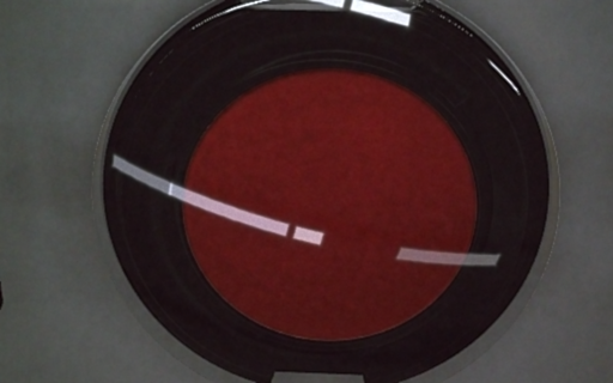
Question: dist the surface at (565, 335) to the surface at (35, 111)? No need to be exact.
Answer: I'd say 9 centimeters.

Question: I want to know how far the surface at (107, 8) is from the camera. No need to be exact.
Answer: The camera is 9 centimeters from the surface at (107, 8).

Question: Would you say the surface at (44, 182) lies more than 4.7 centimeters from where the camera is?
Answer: yes

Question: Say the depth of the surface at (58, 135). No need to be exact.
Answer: 9 centimeters from the camera.

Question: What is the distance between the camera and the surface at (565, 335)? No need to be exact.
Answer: The camera is 10 centimeters from the surface at (565, 335).

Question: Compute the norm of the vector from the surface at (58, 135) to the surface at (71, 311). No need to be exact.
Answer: Around 3 centimeters.

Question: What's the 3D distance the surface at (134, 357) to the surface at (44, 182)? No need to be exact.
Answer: About 3 centimeters.

